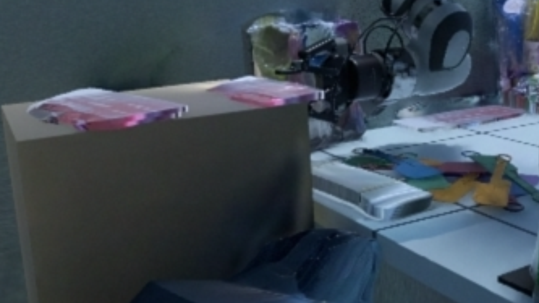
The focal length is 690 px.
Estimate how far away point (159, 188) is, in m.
0.835
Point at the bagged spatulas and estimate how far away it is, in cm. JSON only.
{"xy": [285, 93], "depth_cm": 94.3}
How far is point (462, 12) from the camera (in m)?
1.105
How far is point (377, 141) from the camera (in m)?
1.333
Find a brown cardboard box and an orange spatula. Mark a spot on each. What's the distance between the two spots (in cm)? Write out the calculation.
Brown cardboard box: pixel (229, 157), depth ≈ 87.3 cm
Orange spatula: pixel (500, 193), depth ≈ 93.6 cm
Offset across the image ≈ 36.7 cm
Depth offset = 93.6 - 87.3 = 6.3 cm
Total distance = √(offset across the image² + depth offset²) = √(36.7² + 6.3²) = 37.2 cm
